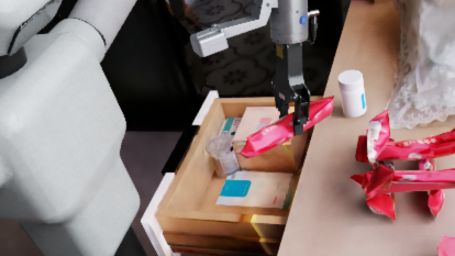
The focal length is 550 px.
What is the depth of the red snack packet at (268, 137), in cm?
88.4
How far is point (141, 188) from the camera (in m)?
2.511
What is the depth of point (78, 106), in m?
0.862
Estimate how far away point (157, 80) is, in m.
2.684
